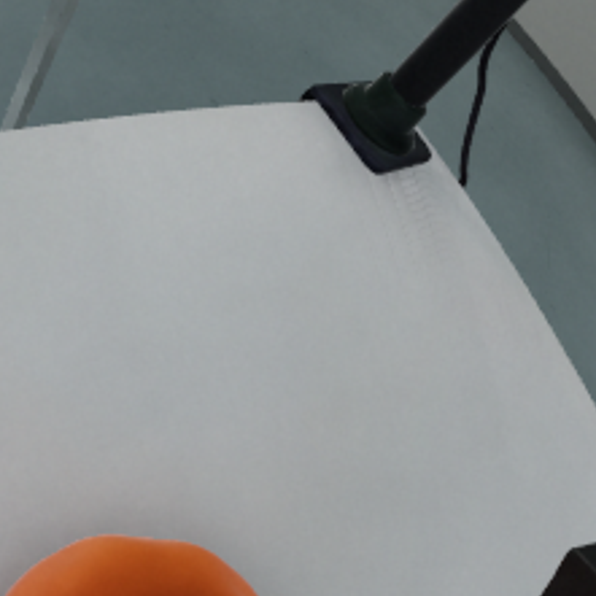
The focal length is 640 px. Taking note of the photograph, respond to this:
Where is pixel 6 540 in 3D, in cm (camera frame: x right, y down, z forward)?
(-7.7, 6.9, 15.6)

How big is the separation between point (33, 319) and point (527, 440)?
25.8cm

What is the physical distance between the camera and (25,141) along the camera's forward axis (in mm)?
223

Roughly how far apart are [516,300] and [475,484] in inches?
5.59

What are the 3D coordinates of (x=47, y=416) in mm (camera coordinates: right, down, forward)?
(-75, 37, 181)

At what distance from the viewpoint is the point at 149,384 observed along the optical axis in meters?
0.208

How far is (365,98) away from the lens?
1.196ft

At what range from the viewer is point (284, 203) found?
29.6cm

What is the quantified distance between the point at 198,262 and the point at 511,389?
193 millimetres

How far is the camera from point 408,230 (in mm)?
349

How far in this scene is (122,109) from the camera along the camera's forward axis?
1.352 meters

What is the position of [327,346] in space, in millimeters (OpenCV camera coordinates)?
(13, 20, 268)

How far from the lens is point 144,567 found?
0.130 meters

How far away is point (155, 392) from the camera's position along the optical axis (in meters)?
0.208

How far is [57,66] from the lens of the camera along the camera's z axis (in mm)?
1299

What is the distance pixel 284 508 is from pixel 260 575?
0.027 meters

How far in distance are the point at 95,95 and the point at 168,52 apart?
32.3 cm

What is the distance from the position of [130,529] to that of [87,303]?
0.255 feet

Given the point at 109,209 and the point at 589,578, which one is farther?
the point at 109,209
